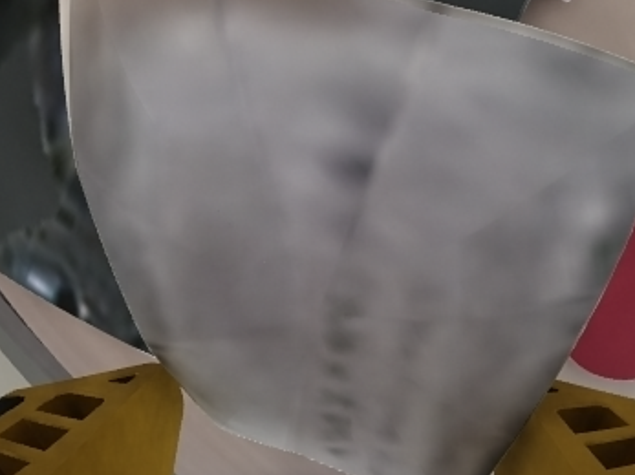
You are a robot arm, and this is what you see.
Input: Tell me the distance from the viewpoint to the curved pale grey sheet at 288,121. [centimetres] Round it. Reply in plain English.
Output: The image puts the curved pale grey sheet at 288,121 at a depth of 6 centimeters.
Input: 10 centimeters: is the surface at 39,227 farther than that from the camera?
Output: yes
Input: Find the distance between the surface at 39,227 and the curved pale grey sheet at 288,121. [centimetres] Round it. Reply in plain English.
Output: A string stretched from the surface at 39,227 to the curved pale grey sheet at 288,121 would measure 16 centimeters.
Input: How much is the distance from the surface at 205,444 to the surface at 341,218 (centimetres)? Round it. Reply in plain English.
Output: Measured in 3D, the distance from the surface at 205,444 to the surface at 341,218 is 20 centimeters.
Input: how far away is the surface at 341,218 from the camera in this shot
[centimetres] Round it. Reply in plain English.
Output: The range from the camera to the surface at 341,218 is 6 centimeters.
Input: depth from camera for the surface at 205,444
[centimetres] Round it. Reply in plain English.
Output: From the viewpoint of this photo, the surface at 205,444 is 22 centimeters away.
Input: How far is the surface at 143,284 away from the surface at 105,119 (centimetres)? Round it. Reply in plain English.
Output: The real-world distance between the surface at 143,284 and the surface at 105,119 is approximately 3 centimeters.
